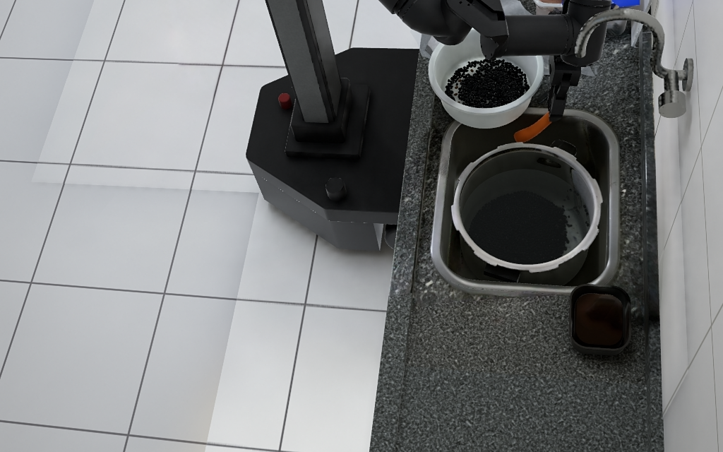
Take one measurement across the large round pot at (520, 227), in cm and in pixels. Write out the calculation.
Real size ≈ 31.3 cm
Opposite edges: (451, 205), (600, 215)
Size in the image = √((600 − 451)² + (215 − 205)²) = 149 px
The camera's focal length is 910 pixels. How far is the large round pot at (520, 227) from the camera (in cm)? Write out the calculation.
Depth = focal length × real size ÷ size in the image = 910 × 31.3 ÷ 149 = 191.2 cm
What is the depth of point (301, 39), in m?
2.254
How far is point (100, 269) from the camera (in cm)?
288.9
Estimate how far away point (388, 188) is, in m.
2.561
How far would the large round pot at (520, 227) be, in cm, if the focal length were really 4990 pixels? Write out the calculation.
Depth = focal length × real size ÷ size in the image = 4990 × 31.3 ÷ 149 = 1048.2 cm
